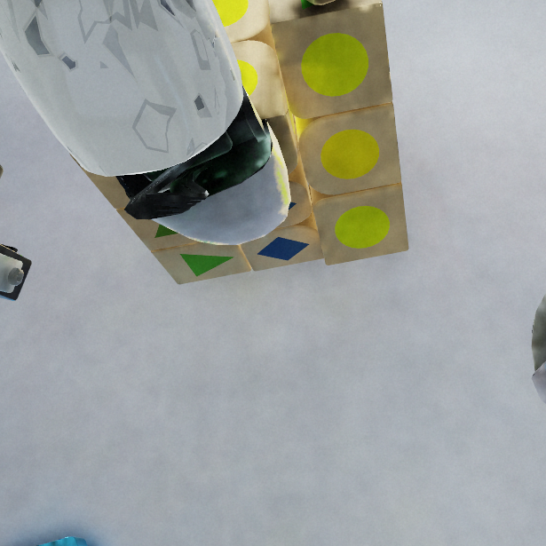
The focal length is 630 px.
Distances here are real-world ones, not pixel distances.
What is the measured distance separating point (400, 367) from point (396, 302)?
29 millimetres

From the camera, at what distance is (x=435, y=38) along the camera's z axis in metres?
0.32

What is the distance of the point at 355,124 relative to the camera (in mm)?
178

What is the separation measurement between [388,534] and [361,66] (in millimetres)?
168

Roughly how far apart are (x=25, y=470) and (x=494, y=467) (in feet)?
0.62

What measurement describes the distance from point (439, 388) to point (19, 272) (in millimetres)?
173

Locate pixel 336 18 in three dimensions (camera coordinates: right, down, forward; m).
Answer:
(0.017, -0.066, 0.156)

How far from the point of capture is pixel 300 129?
7.15 inches

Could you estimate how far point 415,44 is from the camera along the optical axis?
0.32m

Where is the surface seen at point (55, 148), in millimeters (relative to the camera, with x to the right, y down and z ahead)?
(-116, -68, 344)

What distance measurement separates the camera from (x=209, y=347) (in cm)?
27.9

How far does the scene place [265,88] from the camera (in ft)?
0.54

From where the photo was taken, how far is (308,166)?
18.8 cm

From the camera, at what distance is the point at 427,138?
0.982 ft

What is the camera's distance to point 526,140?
0.29m

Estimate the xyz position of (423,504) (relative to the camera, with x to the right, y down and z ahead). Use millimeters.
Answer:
(57, 86, 236)
